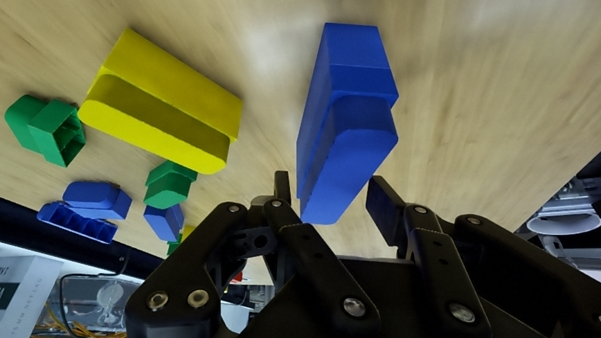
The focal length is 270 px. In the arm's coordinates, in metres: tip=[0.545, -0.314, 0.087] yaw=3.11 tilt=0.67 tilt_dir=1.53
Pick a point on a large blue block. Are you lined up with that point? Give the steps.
Large blue block: pixel (345, 40)
Where the gripper would land if lowered straight down: (325, 164)
Offset right in the picture ≈ 0.003 m
Offset up in the picture ≈ 0.064 m
Picture right, in the arm's axes = (cos(yaw), sin(yaw)) = (cos(3.11), sin(3.11)) = (-1.000, 0.032)
Picture up, in the arm's axes = (-sin(yaw), cos(yaw)) = (-0.032, -1.000)
Move = offset right × picture right + offset up × picture up = 0.003 × (-1.000, 0.032) + 0.064 × (-0.032, -1.000) = (-0.005, -0.064) m
New position = tip + move = (0.545, -0.314) + (-0.005, -0.064) = (0.540, -0.378) m
Length of the move = √((-0.005)² + (-0.064)²) = 0.064 m
Lined up (within 0.02 m)? 0.064 ≥ 0.02, so no
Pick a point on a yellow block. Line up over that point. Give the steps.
Yellow block: pixel (200, 112)
Where the gripper would land if lowered straight down: (325, 164)
Offset right in the picture ≈ -0.084 m
Offset up in the picture ≈ 0.015 m
Picture right, in the arm's axes = (cos(yaw), sin(yaw)) = (cos(3.11), sin(3.11)) = (-1.000, 0.032)
Picture up, in the arm's axes = (-sin(yaw), cos(yaw)) = (-0.032, -1.000)
Move = offset right × picture right + offset up × picture up = -0.084 × (-1.000, 0.032) + 0.015 × (-0.032, -1.000) = (0.084, -0.018) m
New position = tip + move = (0.545, -0.314) + (0.084, -0.018) = (0.629, -0.332) m
Length of the move = √(0.084² + (-0.018)²) = 0.086 m
Lined up to begin with (within 0.02 m)? 0.086 ≥ 0.02, so no
